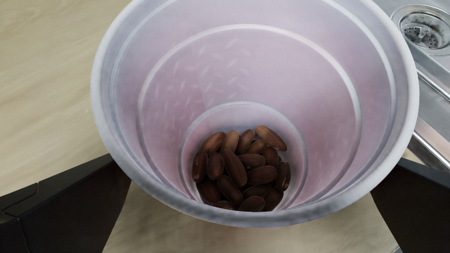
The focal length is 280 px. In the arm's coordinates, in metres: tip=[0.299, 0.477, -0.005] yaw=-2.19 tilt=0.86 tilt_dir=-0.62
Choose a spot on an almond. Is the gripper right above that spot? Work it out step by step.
Almond: at (228, 158)
Going straight down, the gripper lands at: (242, 199)
Gap right in the picture ~ -0.008 m
Gap up in the picture ~ 0.023 m
Picture right, in the arm's axes = (cos(yaw), sin(yaw)) = (cos(-2.19), sin(-2.19)) = (-0.580, -0.814)
Picture up, in the arm's axes = (-sin(yaw), cos(yaw)) = (0.814, -0.580)
Move = gap right * picture right + gap up * picture up = -0.008 * (-0.580, -0.814) + 0.023 * (0.814, -0.580) = (0.023, -0.007) m
Target = tip + move = (0.299, 0.477) + (0.023, -0.007) = (0.322, 0.470) m
Distance to move = sqrt(0.023**2 + (-0.007)**2) = 0.024 m
Lined up (within 0.02 m)? 0.024 >= 0.02, so no
